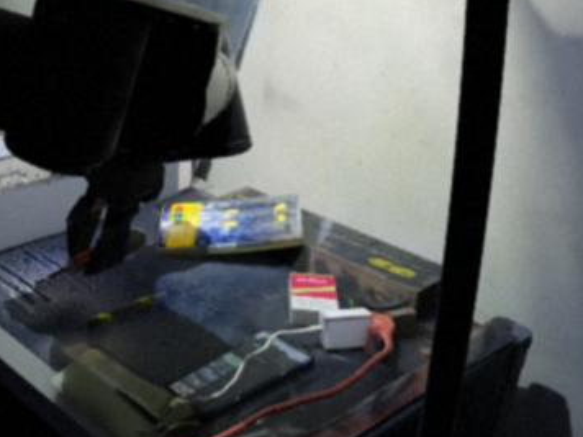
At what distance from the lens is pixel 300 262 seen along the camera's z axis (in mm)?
1167

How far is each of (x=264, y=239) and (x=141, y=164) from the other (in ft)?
0.868

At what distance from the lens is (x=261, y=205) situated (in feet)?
3.960

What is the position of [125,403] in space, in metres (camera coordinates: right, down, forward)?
(-0.167, 0.186, 0.852)

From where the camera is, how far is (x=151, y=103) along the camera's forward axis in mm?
639

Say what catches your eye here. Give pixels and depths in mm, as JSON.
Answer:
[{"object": "blue yellow flat package", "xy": [205, 220], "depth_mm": 1195}, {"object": "orange extension cord", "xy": [384, 344], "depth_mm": 980}, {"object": "white phone charger", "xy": [344, 331], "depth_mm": 997}, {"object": "beige cloth", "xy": [117, 411], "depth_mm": 841}]

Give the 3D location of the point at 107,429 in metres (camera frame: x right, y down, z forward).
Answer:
(-0.180, 0.207, 0.825)

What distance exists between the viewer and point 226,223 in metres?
1.185

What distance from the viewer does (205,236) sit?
3.830ft

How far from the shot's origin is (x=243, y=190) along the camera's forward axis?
130.6 cm

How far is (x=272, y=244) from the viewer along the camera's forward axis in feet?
3.770

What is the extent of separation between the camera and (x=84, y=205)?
0.995m
